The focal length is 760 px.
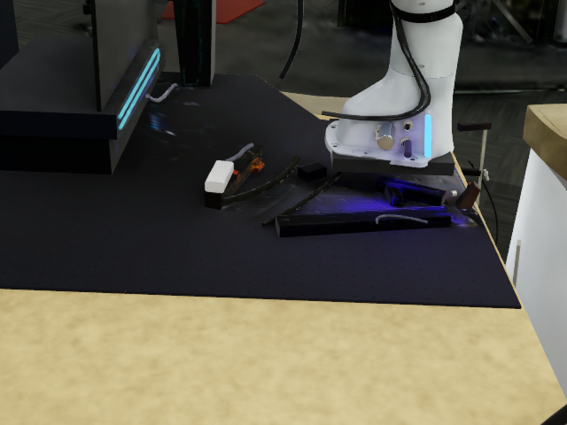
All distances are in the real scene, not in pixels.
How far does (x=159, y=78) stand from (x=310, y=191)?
65.0 cm

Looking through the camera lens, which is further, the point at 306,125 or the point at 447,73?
the point at 306,125

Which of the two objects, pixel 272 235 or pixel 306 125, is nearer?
pixel 272 235

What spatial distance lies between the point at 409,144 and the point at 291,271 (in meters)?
0.292

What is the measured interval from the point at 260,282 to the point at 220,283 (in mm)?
59

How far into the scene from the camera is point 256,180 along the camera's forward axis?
4.513ft

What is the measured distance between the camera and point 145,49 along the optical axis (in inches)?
63.87

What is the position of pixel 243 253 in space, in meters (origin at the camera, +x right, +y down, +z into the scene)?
(-0.062, 0.063, 1.163)

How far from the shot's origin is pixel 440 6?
114.2 centimetres

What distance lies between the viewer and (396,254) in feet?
3.857

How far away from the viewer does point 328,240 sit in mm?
1205

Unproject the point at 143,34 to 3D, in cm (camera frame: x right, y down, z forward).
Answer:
(-30.7, -39.1, 166.8)

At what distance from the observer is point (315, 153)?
1.481 meters

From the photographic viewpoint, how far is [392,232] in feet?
4.044

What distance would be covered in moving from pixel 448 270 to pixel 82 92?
736mm

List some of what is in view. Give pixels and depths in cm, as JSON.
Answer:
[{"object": "black screen", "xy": [97, 76], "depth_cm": 129.6}]

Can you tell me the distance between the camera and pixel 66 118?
4.310 feet
